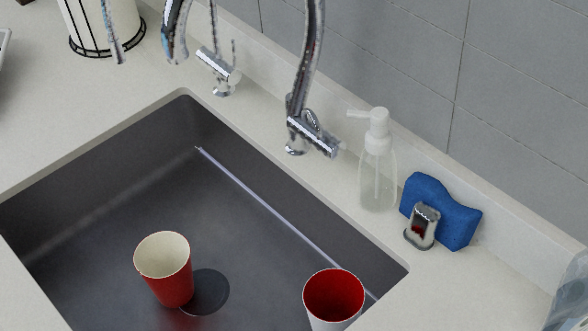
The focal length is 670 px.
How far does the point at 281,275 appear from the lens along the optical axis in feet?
3.720

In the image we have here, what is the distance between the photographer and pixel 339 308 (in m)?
1.073

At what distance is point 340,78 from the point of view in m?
1.034

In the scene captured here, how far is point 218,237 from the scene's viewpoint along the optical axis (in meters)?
1.195

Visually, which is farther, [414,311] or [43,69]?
[43,69]

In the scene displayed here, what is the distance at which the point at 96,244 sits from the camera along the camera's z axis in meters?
1.204

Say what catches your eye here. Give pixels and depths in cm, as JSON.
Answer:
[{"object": "cup", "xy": [162, 258], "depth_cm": 110.8}, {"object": "blue sponge", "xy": [418, 184], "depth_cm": 94.5}, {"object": "sponge holder", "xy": [429, 222], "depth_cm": 92.3}, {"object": "clear soap pump bottle", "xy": [376, 195], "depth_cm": 96.6}]

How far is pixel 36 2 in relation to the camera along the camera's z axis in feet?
4.724

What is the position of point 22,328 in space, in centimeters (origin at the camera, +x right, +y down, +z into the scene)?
(-36.9, 22.2, 91.1)

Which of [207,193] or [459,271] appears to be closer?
[459,271]

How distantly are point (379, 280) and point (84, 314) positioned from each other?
48.9 cm

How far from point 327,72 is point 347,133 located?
10.2cm

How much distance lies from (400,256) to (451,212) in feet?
0.318

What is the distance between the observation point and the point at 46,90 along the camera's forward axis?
1.242m

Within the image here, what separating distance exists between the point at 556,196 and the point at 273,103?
0.530 meters

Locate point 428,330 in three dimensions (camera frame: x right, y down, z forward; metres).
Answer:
(0.174, 0.214, 0.869)

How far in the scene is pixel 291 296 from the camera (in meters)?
1.105

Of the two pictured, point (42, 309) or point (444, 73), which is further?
point (42, 309)
